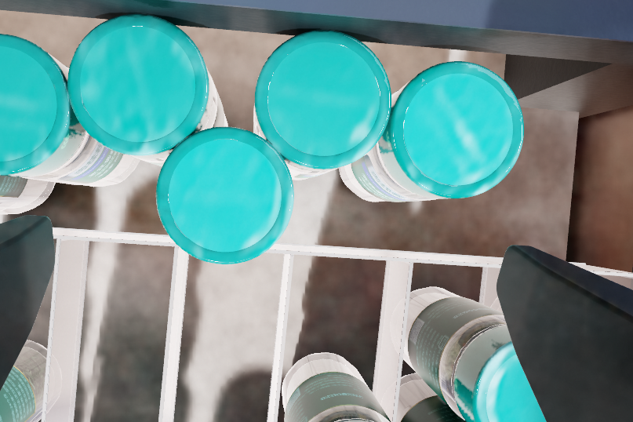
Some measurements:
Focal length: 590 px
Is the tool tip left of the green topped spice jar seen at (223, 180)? nope
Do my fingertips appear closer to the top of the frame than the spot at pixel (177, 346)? yep
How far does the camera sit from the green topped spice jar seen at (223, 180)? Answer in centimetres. about 17.6 centimeters
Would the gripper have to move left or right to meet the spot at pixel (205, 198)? left
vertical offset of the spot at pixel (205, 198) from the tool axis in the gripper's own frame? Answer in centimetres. 1.4 centimeters down
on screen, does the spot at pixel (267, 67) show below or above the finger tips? above
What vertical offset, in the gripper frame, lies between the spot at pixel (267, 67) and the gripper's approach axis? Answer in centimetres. 2.1 centimeters up
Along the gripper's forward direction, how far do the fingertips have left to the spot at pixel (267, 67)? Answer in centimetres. about 7.9 centimeters
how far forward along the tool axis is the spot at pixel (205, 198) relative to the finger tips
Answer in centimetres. about 6.3 centimeters
